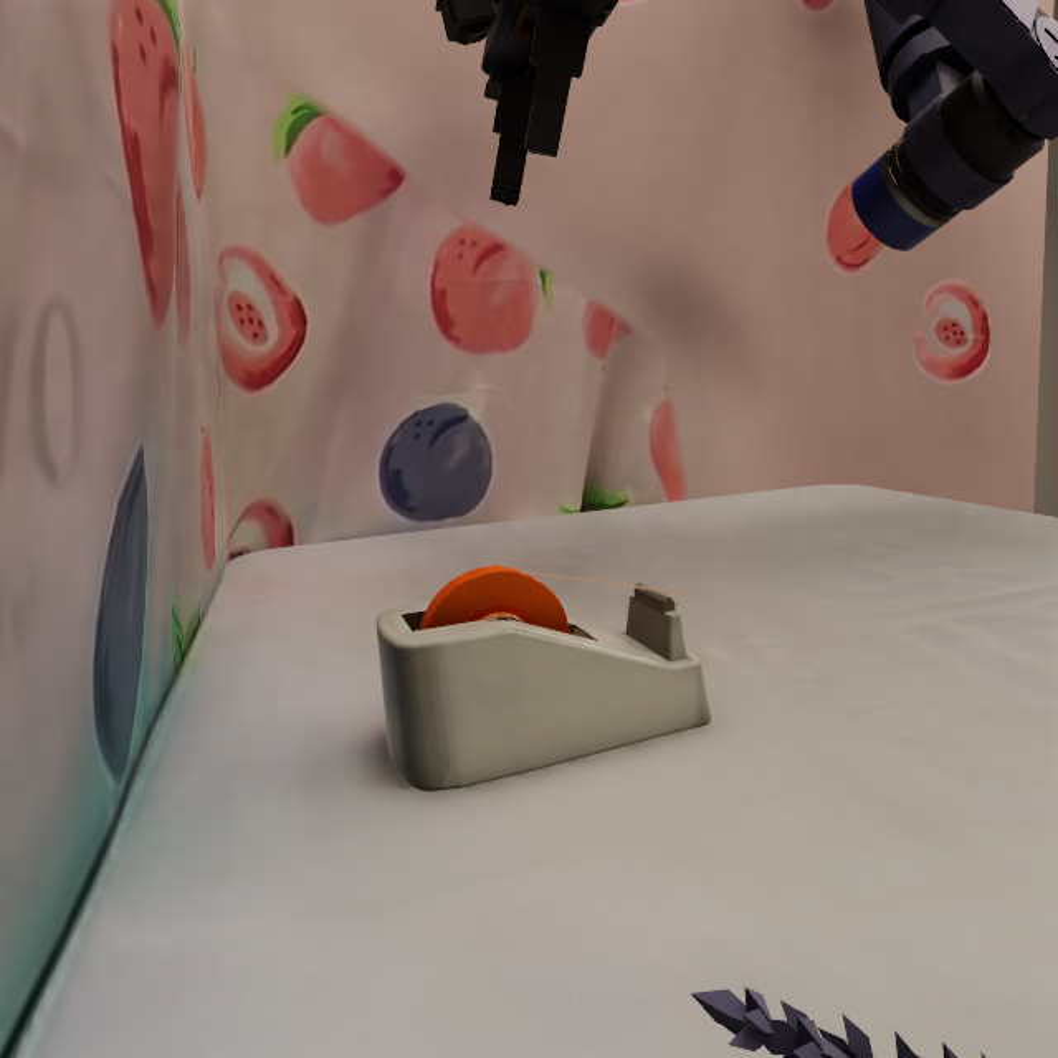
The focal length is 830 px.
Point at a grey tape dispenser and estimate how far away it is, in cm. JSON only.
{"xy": [462, 706], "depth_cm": 27.7}
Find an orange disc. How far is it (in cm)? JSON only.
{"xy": [539, 610], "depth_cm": 30.7}
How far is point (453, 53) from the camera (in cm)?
71.1
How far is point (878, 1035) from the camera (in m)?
0.166
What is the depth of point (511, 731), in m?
0.283
